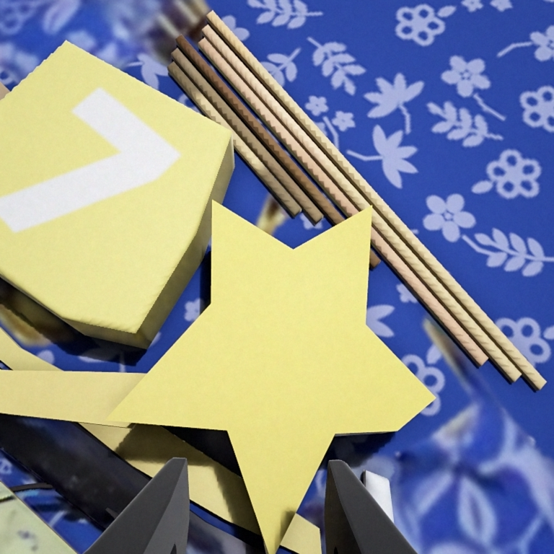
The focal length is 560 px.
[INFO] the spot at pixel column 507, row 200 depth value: 19.4 centimeters
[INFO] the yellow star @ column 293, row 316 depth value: 14.8 centimeters
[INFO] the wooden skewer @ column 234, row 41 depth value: 20.6 centimeters
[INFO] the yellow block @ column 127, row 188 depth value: 16.6 centimeters
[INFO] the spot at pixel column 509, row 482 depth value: 16.6 centimeters
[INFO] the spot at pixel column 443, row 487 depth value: 16.6 centimeters
